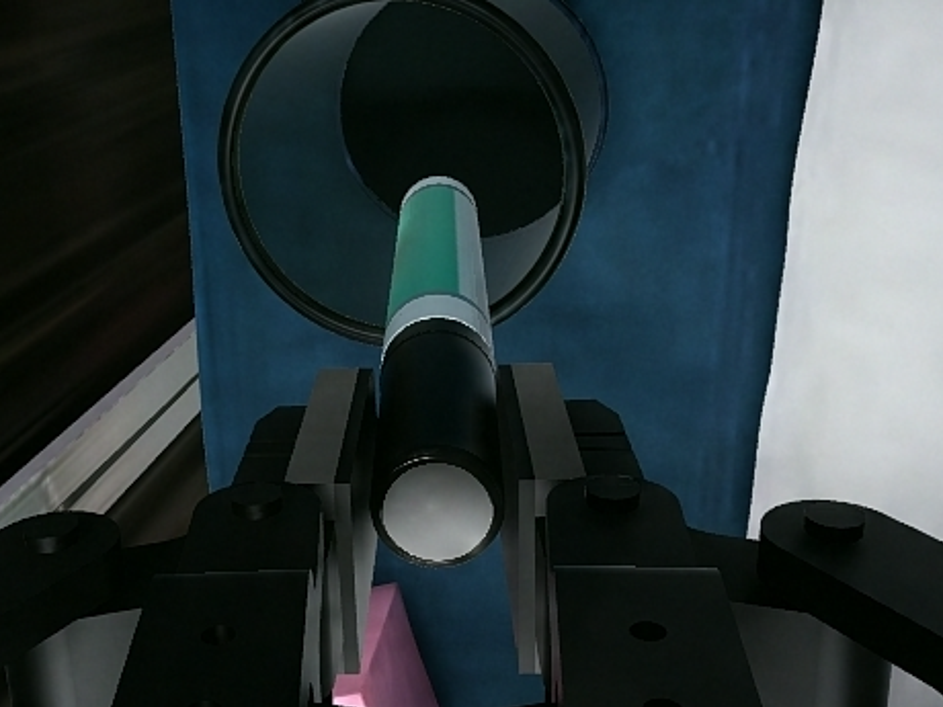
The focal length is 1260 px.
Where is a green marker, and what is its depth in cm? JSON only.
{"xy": [421, 267], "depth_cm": 20.0}
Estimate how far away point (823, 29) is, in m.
0.35
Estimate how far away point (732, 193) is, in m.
0.38
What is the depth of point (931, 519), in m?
0.39
